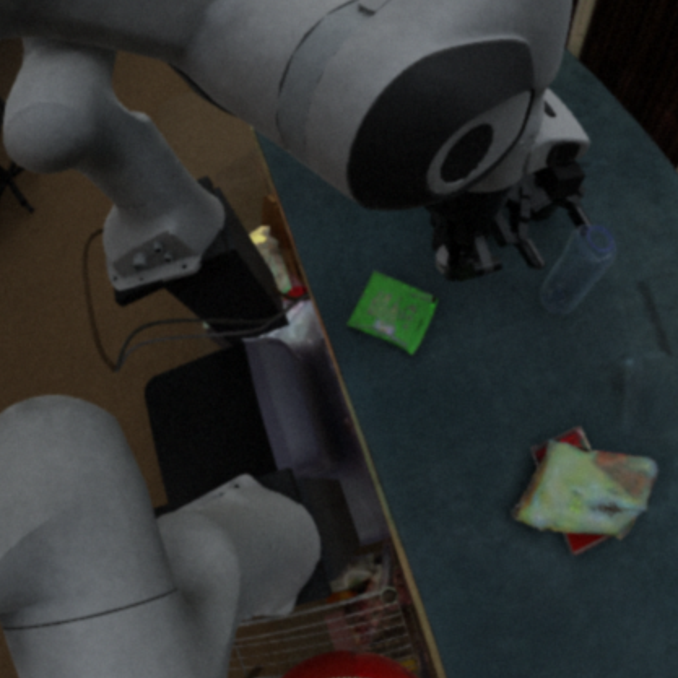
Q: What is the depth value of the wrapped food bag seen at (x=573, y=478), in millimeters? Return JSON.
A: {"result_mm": 437}
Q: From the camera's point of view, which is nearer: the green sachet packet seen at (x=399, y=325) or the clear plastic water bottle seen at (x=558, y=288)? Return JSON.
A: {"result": "clear plastic water bottle"}
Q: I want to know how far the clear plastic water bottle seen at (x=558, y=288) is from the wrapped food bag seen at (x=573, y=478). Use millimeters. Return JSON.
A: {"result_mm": 229}
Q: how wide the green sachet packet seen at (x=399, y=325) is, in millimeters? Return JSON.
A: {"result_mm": 100}
